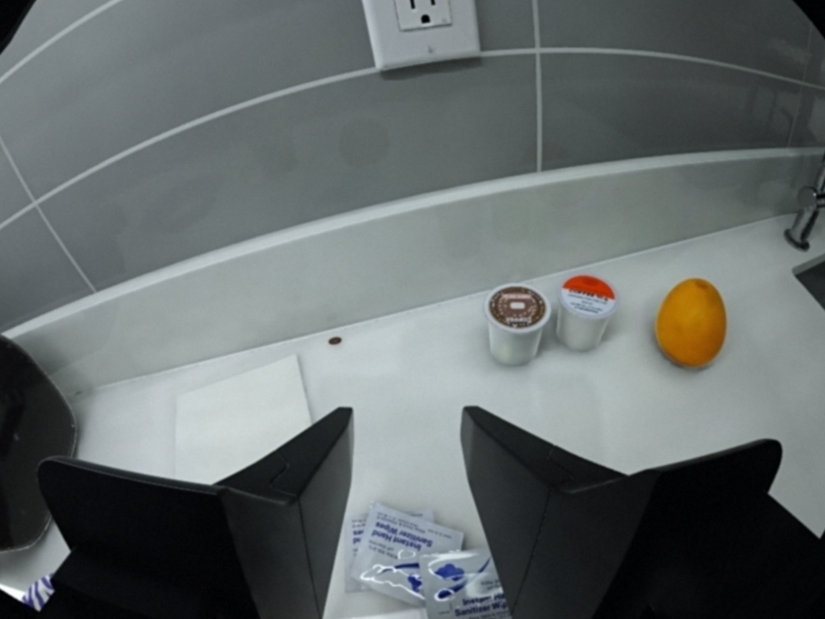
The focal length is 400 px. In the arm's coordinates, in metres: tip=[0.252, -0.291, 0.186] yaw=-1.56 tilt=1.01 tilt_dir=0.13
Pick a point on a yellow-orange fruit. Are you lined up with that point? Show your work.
Yellow-orange fruit: pixel (683, 340)
Where the gripper would land if lowered straight down: (441, 533)
Error right in the image ~ 0.192 m
Error up in the image ~ 0.094 m
Image right, in the arm's axes = (cos(yaw), sin(yaw)) = (cos(-1.56), sin(-1.56)) = (0.011, -1.000)
Image up, in the arm's axes = (-sin(yaw), cos(yaw)) = (1.000, 0.011)
Move = error right * image right + error up * image up = 0.192 * (0.011, -1.000) + 0.094 * (1.000, 0.011) = (0.096, -0.191) m
New position = tip + move = (0.252, -0.291) + (0.096, -0.191) = (0.348, -0.482) m
Distance to move = sqrt(0.096**2 + (-0.191)**2) = 0.214 m
Lined up (within 0.02 m)? 0.214 >= 0.02, so no
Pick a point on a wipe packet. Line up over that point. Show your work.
Wipe packet: pixel (379, 546)
Where the gripper would land if lowered straight down: (441, 533)
Error right in the image ~ -0.038 m
Error up in the image ~ -0.007 m
Image right, in the arm's axes = (cos(yaw), sin(yaw)) = (cos(-1.56), sin(-1.56)) = (0.011, -1.000)
Image up, in the arm's axes = (-sin(yaw), cos(yaw)) = (1.000, 0.011)
Move = error right * image right + error up * image up = -0.038 * (0.011, -1.000) + (-0.007) * (1.000, 0.011) = (-0.007, 0.038) m
New position = tip + move = (0.252, -0.291) + (-0.007, 0.038) = (0.245, -0.253) m
Distance to move = sqrt((-0.007)**2 + 0.038**2) = 0.039 m
Lined up before the move (within 0.02 m)? 0.039 >= 0.02, so no
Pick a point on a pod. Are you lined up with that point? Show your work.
Pod: pixel (511, 303)
Where the gripper would land if lowered straight down: (441, 533)
Error right in the image ~ 0.065 m
Error up in the image ~ 0.140 m
Image right, in the arm's axes = (cos(yaw), sin(yaw)) = (cos(-1.56), sin(-1.56)) = (0.011, -1.000)
Image up, in the arm's axes = (-sin(yaw), cos(yaw)) = (1.000, 0.011)
Move = error right * image right + error up * image up = 0.065 * (0.011, -1.000) + 0.140 * (1.000, 0.011) = (0.141, -0.063) m
New position = tip + move = (0.252, -0.291) + (0.141, -0.063) = (0.393, -0.354) m
Distance to move = sqrt(0.141**2 + (-0.063)**2) = 0.154 m
Lined up (within 0.02 m)? 0.154 >= 0.02, so no
